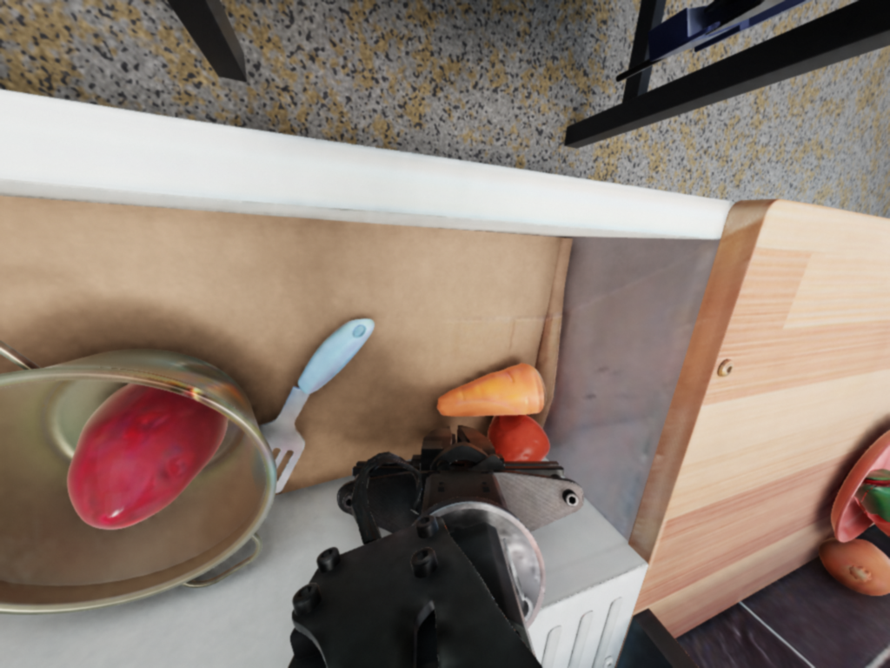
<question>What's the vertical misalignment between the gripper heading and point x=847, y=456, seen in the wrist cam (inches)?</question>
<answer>down by 0.4</answer>
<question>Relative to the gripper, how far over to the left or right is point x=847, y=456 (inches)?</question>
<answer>right by 10.0</answer>
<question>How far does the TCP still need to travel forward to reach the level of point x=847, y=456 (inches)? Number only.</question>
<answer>0.5</answer>
